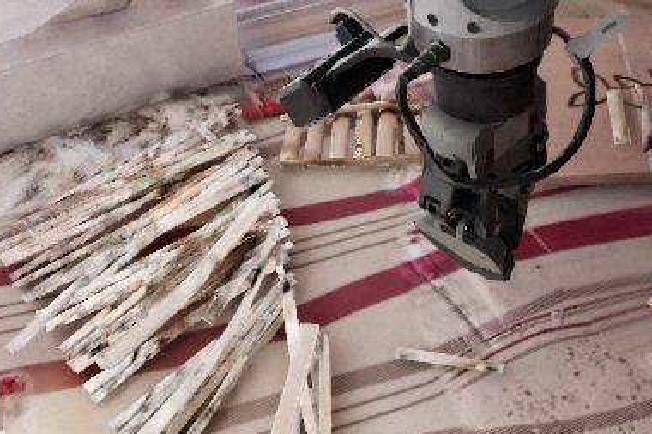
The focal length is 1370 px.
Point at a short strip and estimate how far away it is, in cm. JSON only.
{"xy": [416, 354], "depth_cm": 83.3}
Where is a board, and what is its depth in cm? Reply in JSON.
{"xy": [625, 60], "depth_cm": 103.7}
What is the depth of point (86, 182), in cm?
95.8
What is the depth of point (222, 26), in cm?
103.3
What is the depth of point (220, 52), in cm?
104.7
